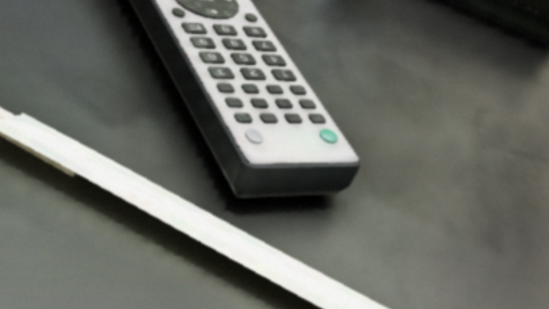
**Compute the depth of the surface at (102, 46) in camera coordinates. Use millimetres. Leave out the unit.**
402

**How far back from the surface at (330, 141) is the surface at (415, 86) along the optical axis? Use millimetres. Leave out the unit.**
100

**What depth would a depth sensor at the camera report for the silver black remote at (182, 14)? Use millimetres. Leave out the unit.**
398

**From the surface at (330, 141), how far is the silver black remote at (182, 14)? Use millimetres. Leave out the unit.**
84

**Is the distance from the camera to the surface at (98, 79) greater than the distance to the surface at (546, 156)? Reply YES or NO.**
NO

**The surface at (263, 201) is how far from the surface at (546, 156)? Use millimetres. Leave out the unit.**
159

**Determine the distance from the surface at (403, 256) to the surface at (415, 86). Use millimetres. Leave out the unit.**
125

